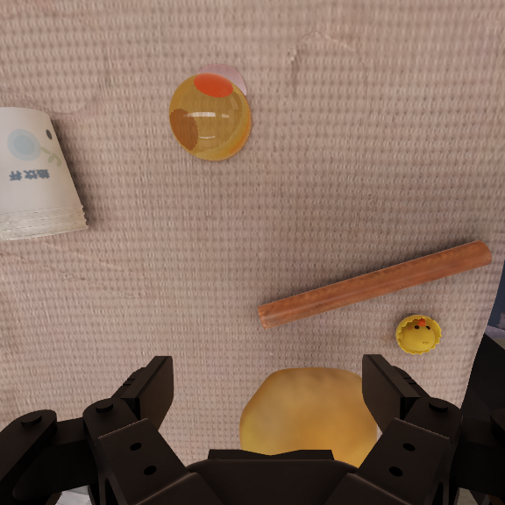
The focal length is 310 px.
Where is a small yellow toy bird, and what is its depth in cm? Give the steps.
Position in the image: (418, 338)
Edges: (406, 345), (428, 327)
Size in the image = sqrt((428 - 406)^2 + (345 - 327)^2) = 28 px
True size ≈ 3.1 cm
Distance = focal length * true size / size in the image = 310 * 3.1 / 28 = 34.3 cm
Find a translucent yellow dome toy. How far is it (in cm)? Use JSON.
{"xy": [229, 93], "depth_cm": 23.9}
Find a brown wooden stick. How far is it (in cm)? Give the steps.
Position in the image: (467, 258)
Edges: (260, 319), (490, 250)
Size in the image = sqrt((490 - 260)^2 + (319 - 250)^2) = 240 px
True size ≈ 23.5 cm
Distance = focal length * true size / size in the image = 310 * 23.5 / 240 = 30.4 cm
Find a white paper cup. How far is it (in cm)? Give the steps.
Position in the image: (41, 174)
Edges: (24, 107), (37, 211)
Size in the image = sqrt((37 - 24)^2 + (211 - 107)^2) = 105 px
True size ≈ 8.7 cm
Distance = focal length * true size / size in the image = 310 * 8.7 / 105 = 25.7 cm
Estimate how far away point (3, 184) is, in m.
0.251
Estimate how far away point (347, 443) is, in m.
0.215
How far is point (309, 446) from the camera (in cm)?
20.4
